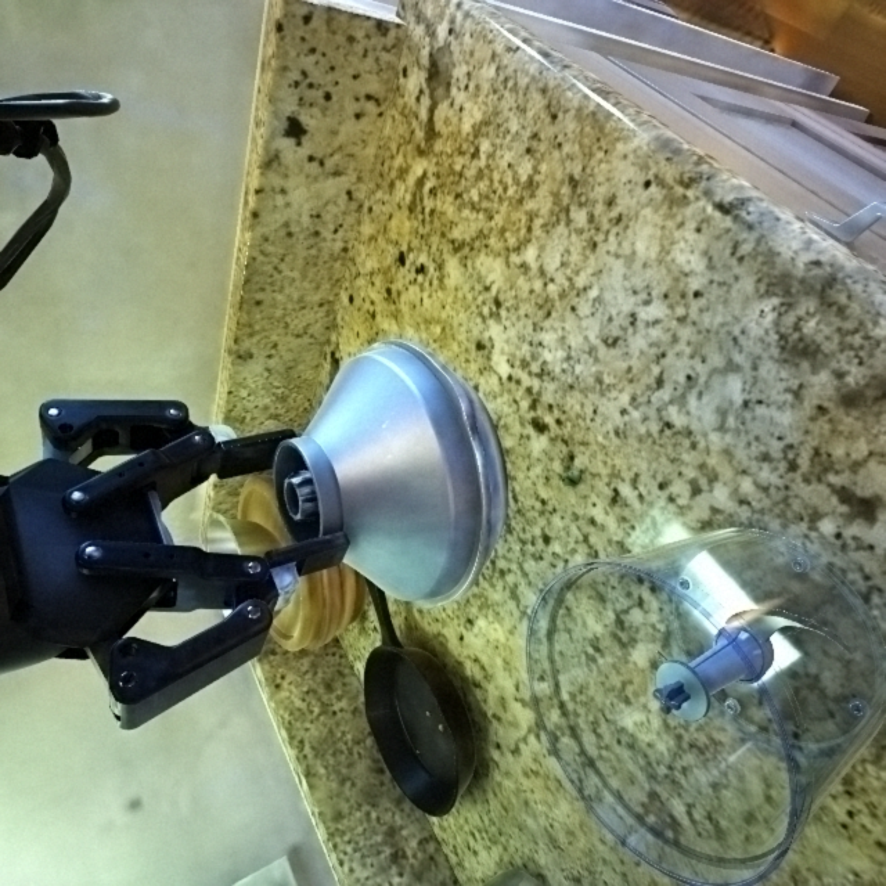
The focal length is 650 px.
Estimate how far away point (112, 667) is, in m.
0.220
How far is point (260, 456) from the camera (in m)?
0.312
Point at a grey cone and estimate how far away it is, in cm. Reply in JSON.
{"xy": [410, 485], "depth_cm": 28.1}
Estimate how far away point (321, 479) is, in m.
0.283
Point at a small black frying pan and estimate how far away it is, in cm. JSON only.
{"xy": [418, 720], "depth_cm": 64.6}
